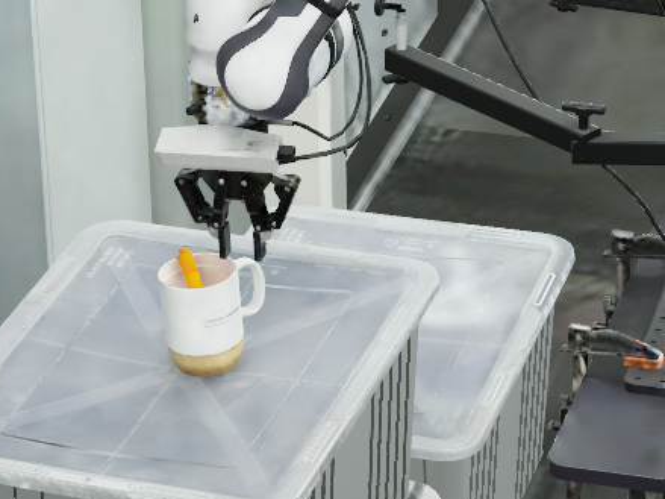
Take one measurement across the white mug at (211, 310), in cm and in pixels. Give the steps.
Actual span ≈ 13.7 cm
Edge pixels: (211, 253), (211, 375)
Span in pixels = 375 - 253 = 122 px
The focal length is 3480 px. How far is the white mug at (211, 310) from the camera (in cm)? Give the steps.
Distance from the camera = focal length · actual span / span in pixels = 3480 · 13.7 / 122 = 390.8 cm
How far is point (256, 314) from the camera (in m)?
4.007
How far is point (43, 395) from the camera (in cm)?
386.6
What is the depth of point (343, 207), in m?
5.061
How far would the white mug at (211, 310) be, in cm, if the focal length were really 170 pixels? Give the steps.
Distance from the camera = focal length · actual span / span in pixels = 170 · 13.7 / 122 = 19.1 cm
